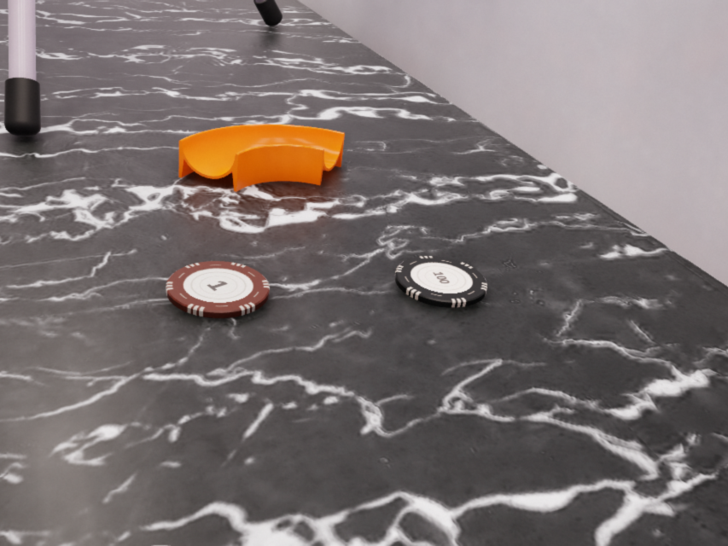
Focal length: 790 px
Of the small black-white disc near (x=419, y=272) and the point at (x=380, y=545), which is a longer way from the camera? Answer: The small black-white disc near (x=419, y=272)
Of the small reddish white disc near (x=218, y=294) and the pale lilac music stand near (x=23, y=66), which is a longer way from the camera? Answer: The pale lilac music stand
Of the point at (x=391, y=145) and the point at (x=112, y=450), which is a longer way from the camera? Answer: The point at (x=391, y=145)
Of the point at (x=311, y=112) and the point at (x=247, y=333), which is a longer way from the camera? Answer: The point at (x=311, y=112)
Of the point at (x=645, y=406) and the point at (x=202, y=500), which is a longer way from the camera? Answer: The point at (x=645, y=406)
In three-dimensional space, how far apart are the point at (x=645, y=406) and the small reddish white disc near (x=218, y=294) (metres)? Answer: 0.162 meters
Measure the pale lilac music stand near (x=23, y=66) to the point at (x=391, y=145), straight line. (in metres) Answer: 0.208 meters
